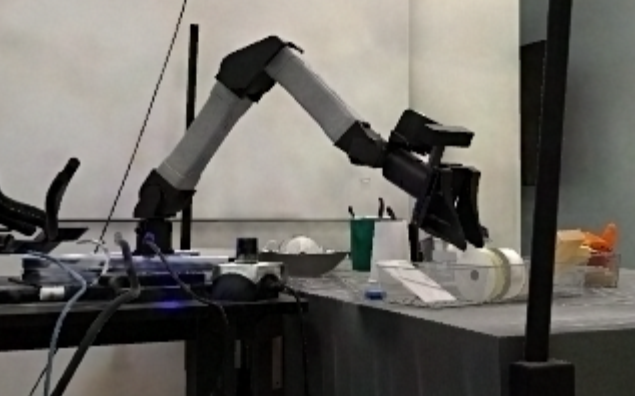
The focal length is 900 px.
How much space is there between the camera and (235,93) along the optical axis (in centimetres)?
150.9

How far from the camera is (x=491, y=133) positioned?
2.74 metres

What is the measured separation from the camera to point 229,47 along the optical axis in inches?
95.62

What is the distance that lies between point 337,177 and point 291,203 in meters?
0.16

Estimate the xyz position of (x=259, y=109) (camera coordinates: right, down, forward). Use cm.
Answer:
(-15.8, -24.5, 245.7)

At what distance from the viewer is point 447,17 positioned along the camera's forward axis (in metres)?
2.69

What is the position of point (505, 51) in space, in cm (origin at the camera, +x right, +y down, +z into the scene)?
(58.7, -45.9, 276.1)

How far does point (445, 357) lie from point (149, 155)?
1444 mm

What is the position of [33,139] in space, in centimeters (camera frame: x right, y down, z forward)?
(-70.3, -14.7, 224.4)

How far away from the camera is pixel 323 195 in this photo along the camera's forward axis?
99.32 inches

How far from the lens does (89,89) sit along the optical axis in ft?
7.53

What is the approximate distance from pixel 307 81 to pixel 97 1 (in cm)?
104.4

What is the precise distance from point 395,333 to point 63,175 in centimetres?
50.3

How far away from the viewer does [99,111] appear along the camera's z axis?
2303 millimetres

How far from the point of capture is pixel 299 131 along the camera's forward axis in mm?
2499

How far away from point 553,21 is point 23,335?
0.99m

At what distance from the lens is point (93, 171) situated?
2296 millimetres
